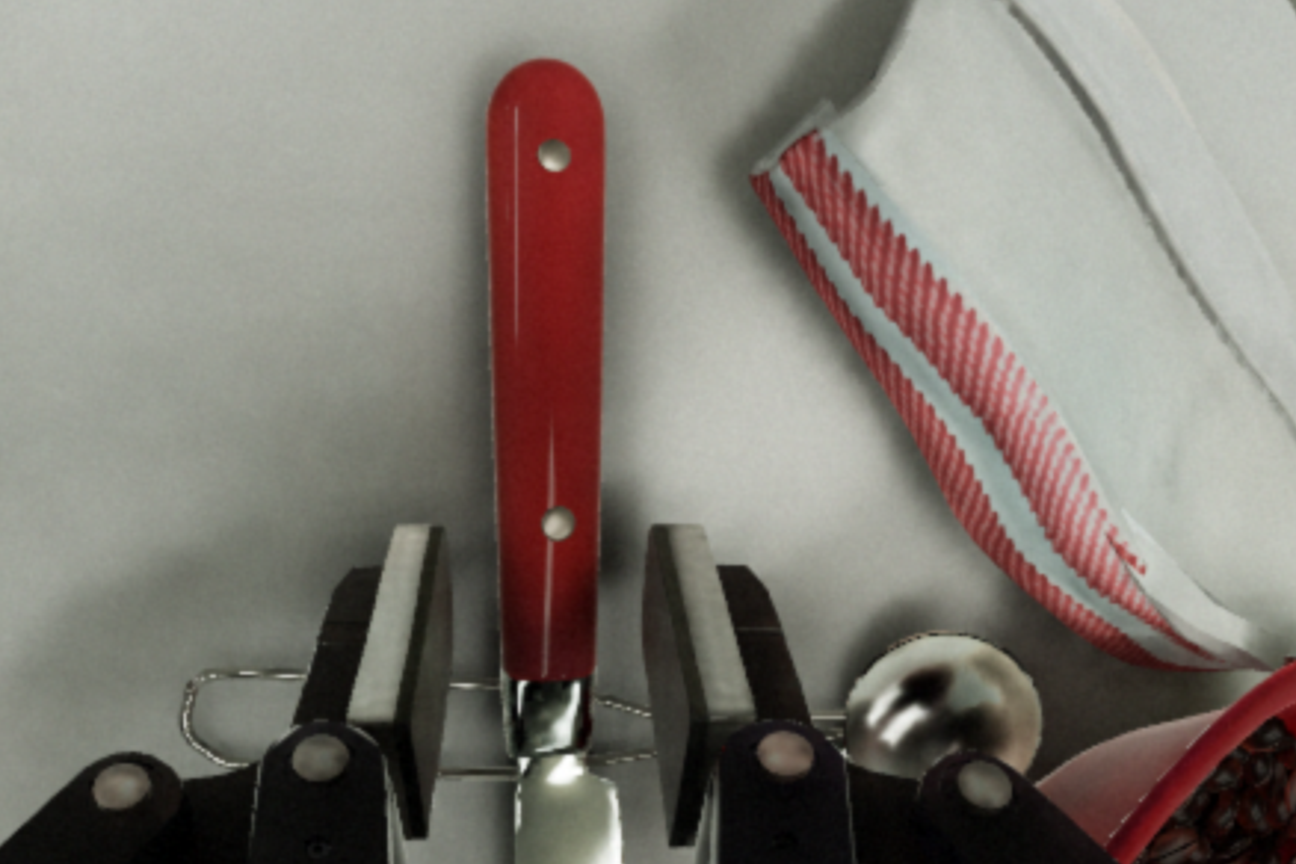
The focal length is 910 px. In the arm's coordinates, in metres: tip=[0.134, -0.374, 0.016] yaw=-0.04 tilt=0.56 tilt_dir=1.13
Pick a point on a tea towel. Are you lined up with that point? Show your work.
Tea towel: at (1001, 267)
Spot straight below the gripper: (531, 572)
Error right in the picture ≈ 0.055 m
Error up in the picture ≈ 0.042 m
Picture right, in the arm's axes = (cos(yaw), sin(yaw)) = (cos(-0.04), sin(-0.04)) = (0.999, -0.040)
Picture up, in the arm's axes = (-sin(yaw), cos(yaw)) = (0.040, 0.999)
Move = error right × picture right + error up × picture up = 0.055 × (0.999, -0.040) + 0.042 × (0.040, 0.999) = (0.057, 0.040) m
Target = tip + move = (0.134, -0.374) + (0.057, 0.040) = (0.191, -0.334) m
Distance to move = √(0.057² + 0.040²) = 0.070 m
Lined up (within 0.02 m)? 0.070 ≥ 0.02, so no
